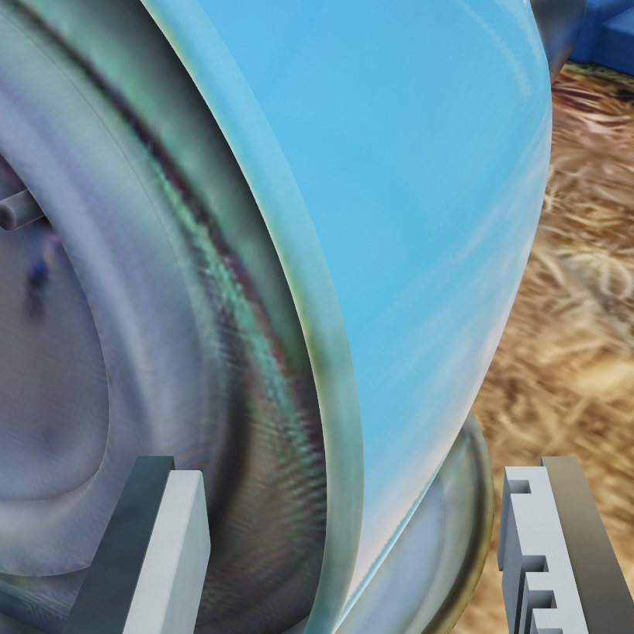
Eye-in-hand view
How far should the hand move laterally to line up with the surface at (596, 303)?

0.076 meters right.

How far should the hand move laterally to line up with the surface at (13, 621)?

0.068 meters left.

How far must the jaws travel forward to reach the level of the surface at (596, 303)?

0.196 meters.

